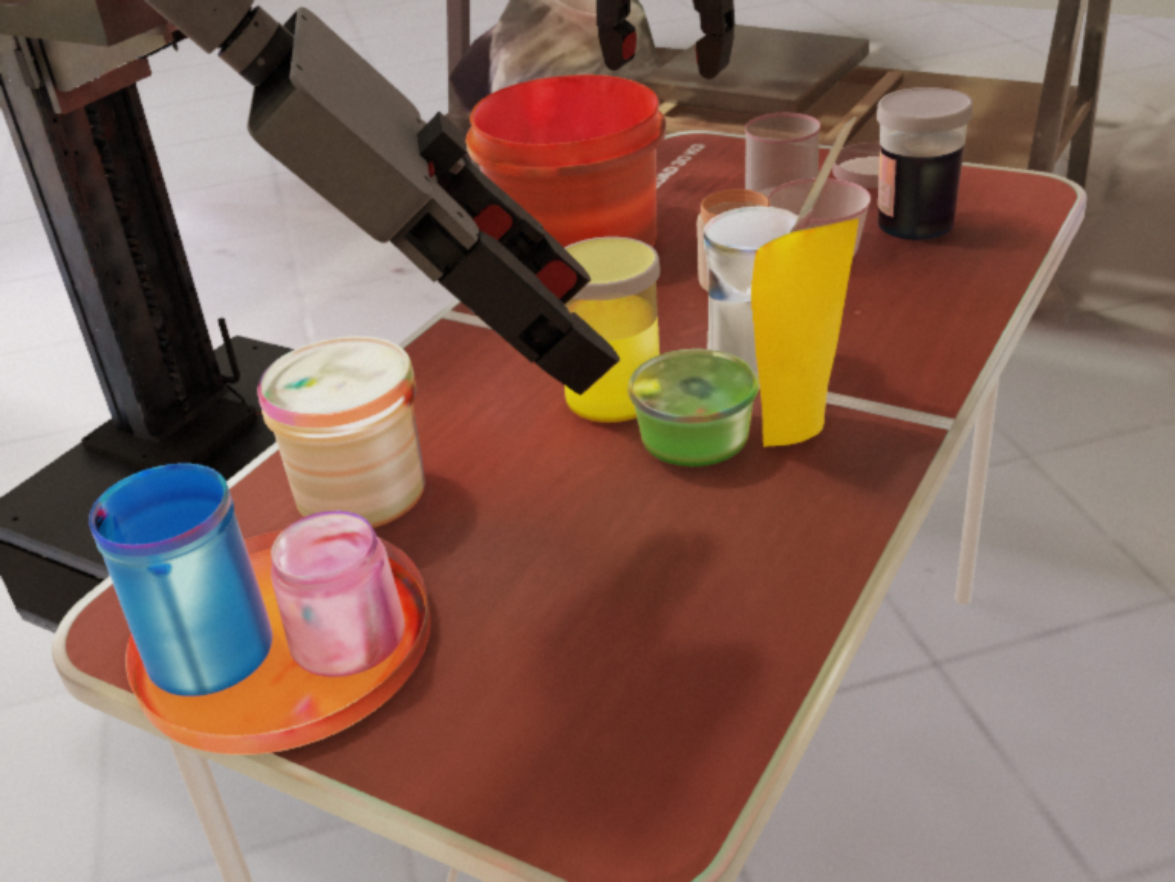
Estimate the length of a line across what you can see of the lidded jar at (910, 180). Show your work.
Real size ≈ 9.2 cm
Edge pixels: (878, 180), (959, 182)
Size in the image = sqrt((959 - 878)^2 + (182 - 180)^2) = 81 px
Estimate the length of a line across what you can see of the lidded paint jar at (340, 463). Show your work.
Real size ≈ 11.8 cm
Edge pixels: (287, 475), (420, 446)
Size in the image = sqrt((420 - 287)^2 + (475 - 446)^2) = 136 px
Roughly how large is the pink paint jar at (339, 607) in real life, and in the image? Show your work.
Real size ≈ 12.7 cm
Edge pixels: (316, 513), (356, 673)
Size in the image = sqrt((356 - 316)^2 + (673 - 513)^2) = 165 px
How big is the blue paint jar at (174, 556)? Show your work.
Real size ≈ 17.6 cm
Edge pixels: (146, 470), (220, 691)
Size in the image = sqrt((220 - 146)^2 + (691 - 470)^2) = 233 px
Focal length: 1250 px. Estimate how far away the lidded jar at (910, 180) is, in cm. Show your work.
Distance from the camera = focal length * real size / size in the image = 1250 * 9.2 / 81 = 142.0 cm
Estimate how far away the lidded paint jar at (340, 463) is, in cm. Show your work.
Distance from the camera = focal length * real size / size in the image = 1250 * 11.8 / 136 = 108.5 cm
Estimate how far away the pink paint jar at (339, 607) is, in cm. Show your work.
Distance from the camera = focal length * real size / size in the image = 1250 * 12.7 / 165 = 96.2 cm
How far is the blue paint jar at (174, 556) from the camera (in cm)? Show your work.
Distance from the camera = focal length * real size / size in the image = 1250 * 17.6 / 233 = 94.4 cm
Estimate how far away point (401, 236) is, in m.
0.816
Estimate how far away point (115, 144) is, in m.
1.573
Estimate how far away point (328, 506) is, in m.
1.093
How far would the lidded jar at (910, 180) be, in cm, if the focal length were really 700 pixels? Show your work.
Distance from the camera = focal length * real size / size in the image = 700 * 9.2 / 81 = 79.5 cm
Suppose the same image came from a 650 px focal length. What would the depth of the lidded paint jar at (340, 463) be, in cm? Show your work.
Distance from the camera = focal length * real size / size in the image = 650 * 11.8 / 136 = 56.4 cm
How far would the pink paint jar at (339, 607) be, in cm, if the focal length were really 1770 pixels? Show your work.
Distance from the camera = focal length * real size / size in the image = 1770 * 12.7 / 165 = 136.2 cm
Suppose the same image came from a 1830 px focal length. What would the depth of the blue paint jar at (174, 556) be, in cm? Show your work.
Distance from the camera = focal length * real size / size in the image = 1830 * 17.6 / 233 = 138.2 cm
